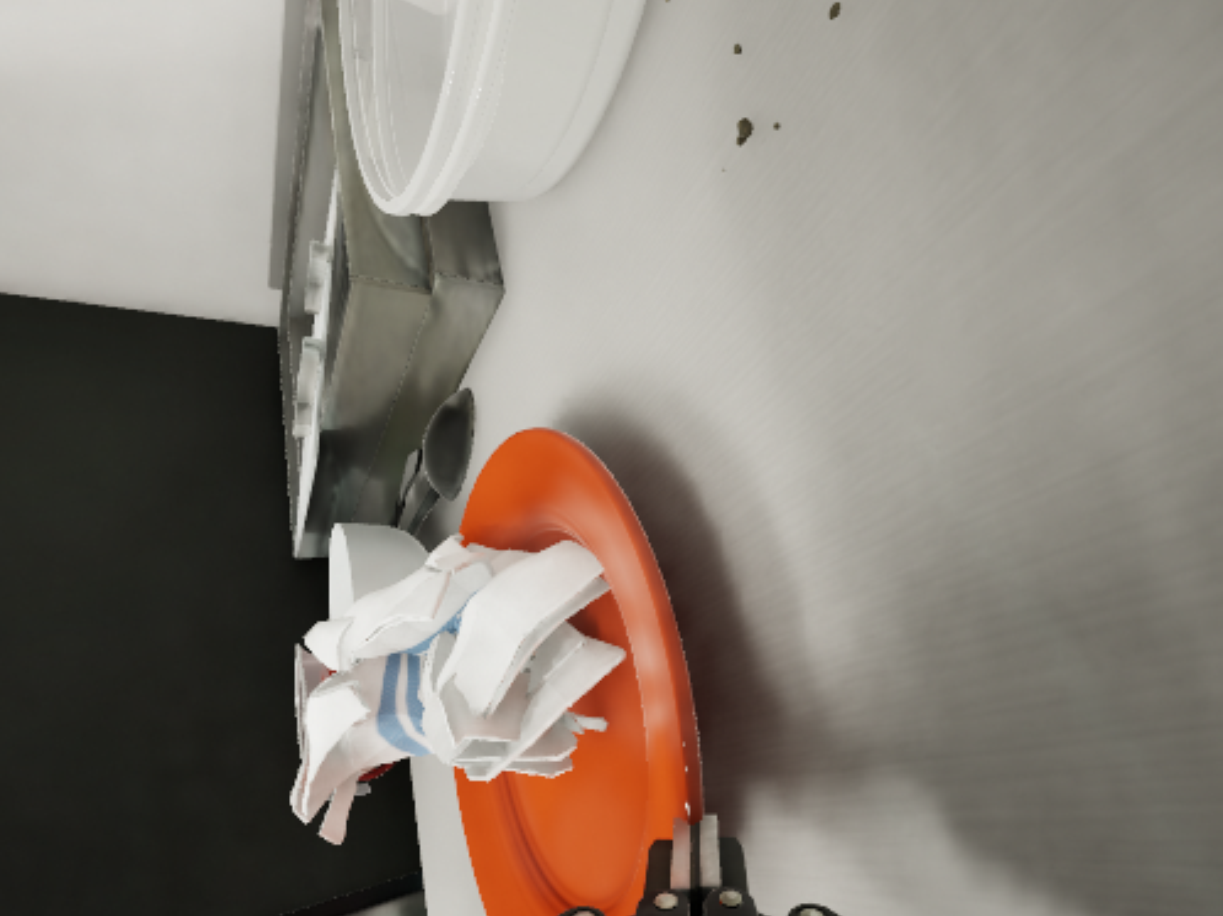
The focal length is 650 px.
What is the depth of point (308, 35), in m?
0.491
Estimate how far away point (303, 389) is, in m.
0.516
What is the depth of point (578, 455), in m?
0.245
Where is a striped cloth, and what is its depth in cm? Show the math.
Pixel: (472, 676)
Opposite edges: (412, 574), (477, 780)
Size in pixels = √((477 - 412)² + (780 - 574)²) = 216 px
True size ≈ 8.0 cm
Distance = focal length · true size / size in pixels = 650 · 8.0 / 216 = 24.1 cm
